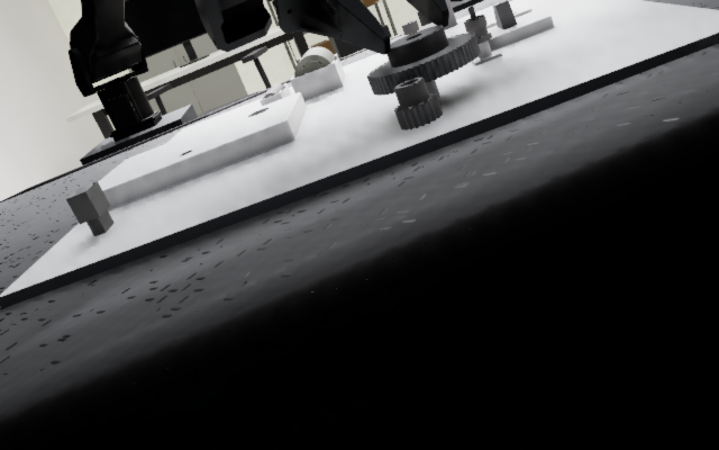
**Question:** Depth ordering question: the large grey gear located at (422,51) in front of the dark stepped cylinder located at (482,32) relative to the camera? Yes or no?
**Answer:** Yes.

**Question:** How far back from the lens is the small grey gear located at (410,102)? Reply in plain English.
**Answer:** Seen from the camera, the small grey gear located at (410,102) lies at a depth of 343 millimetres.

**Question:** For the large grey cylinder located at (311,57) and the spot at pixel (522,232), how much farther from the camera is the first? Reply in plain English.
**Answer:** The extra depth of the large grey cylinder located at (311,57) over the spot at pixel (522,232) is 331 millimetres.

**Question:** Would you say the grey rectangular block located at (85,197) or the spot at pixel (533,95) is farther from the camera? Reply in plain English.
**Answer:** Out of the grey rectangular block located at (85,197) and the spot at pixel (533,95), the one further from the camera is the grey rectangular block located at (85,197).

